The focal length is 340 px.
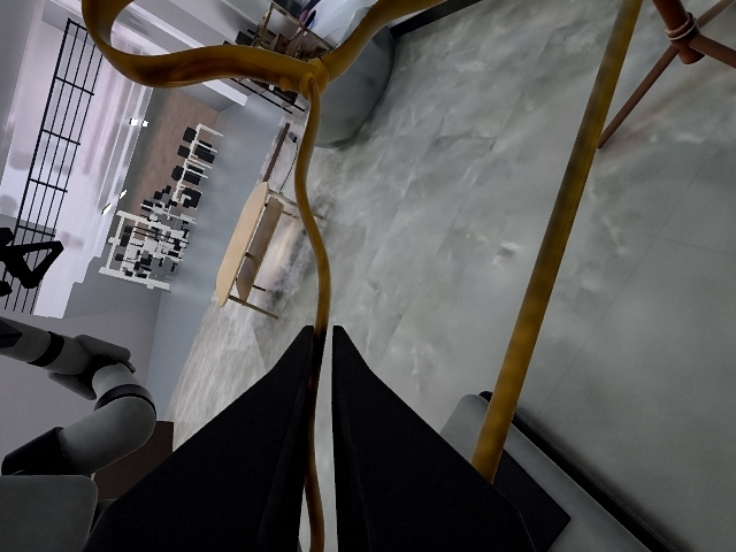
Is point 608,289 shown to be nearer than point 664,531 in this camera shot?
No

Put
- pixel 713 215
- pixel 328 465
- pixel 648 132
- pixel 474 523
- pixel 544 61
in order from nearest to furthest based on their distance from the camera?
pixel 474 523
pixel 713 215
pixel 648 132
pixel 544 61
pixel 328 465

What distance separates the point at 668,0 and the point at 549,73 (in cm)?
57.5

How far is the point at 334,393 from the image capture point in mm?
100

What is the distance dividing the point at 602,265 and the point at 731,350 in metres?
0.296

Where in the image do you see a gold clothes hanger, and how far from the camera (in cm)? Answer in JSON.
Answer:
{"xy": [207, 68], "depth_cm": 11.8}

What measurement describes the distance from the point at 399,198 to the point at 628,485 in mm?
1358

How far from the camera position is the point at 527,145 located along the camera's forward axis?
48.63 inches

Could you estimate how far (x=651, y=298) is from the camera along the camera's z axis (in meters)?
0.840

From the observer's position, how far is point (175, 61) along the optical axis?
113 millimetres

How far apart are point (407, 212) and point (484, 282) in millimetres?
608

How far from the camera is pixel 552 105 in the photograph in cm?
120.2

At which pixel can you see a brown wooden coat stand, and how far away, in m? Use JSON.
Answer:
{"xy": [673, 17], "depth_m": 0.738}

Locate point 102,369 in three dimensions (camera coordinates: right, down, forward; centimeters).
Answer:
(-53.4, 18.9, 63.6)

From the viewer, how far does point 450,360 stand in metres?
1.224

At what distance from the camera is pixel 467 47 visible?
5.483 ft

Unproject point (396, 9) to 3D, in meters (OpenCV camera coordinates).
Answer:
(0.010, -0.105, 0.135)

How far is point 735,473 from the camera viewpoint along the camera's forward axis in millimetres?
671

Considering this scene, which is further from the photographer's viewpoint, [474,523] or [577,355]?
[577,355]
